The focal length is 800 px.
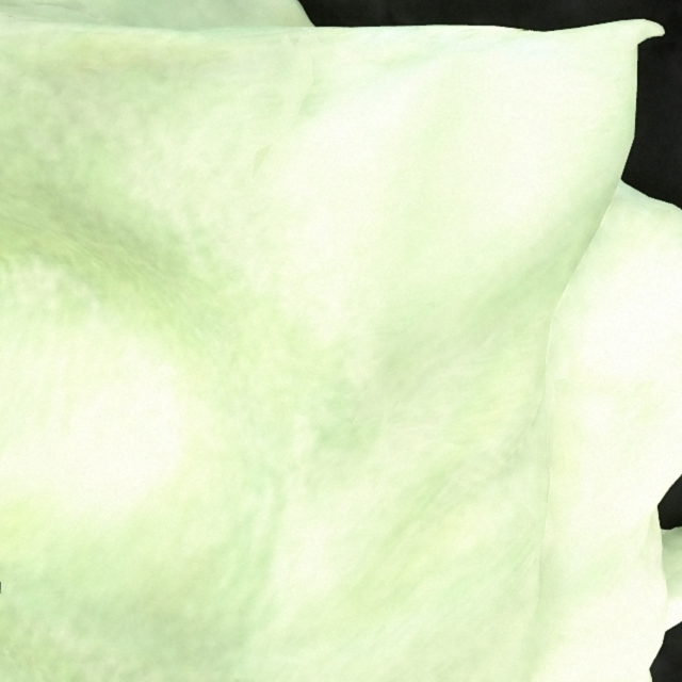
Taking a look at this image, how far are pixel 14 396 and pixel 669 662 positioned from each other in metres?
0.191

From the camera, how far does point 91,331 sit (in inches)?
3.77

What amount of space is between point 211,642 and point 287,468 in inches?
0.78

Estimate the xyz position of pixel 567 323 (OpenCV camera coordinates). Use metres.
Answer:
(0.036, -0.003, 0.129)

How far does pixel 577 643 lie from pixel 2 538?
3.52 inches

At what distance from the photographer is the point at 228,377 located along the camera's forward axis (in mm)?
88

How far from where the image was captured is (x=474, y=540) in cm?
9.8

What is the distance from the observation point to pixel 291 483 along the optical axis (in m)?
0.086

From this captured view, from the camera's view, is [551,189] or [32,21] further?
[551,189]

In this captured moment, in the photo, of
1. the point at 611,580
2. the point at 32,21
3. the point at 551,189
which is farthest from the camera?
the point at 611,580

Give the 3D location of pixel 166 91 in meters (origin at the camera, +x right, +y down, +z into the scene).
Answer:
(-0.016, -0.023, 0.072)

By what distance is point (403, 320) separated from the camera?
0.082m

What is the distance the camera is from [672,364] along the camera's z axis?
136mm

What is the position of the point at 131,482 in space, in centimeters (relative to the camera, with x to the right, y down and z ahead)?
(-2.4, 1.6, 9.2)

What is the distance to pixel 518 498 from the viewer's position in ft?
0.340

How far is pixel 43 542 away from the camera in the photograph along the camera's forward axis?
89 millimetres

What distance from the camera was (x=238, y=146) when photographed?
0.242 feet

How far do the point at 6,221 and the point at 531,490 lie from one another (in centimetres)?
7.2

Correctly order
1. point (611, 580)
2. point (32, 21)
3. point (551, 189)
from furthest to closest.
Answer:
point (611, 580) → point (551, 189) → point (32, 21)

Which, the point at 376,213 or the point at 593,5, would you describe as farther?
the point at 593,5

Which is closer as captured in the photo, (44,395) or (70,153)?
(70,153)

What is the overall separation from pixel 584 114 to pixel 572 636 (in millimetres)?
81

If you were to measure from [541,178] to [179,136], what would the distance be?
0.139 ft
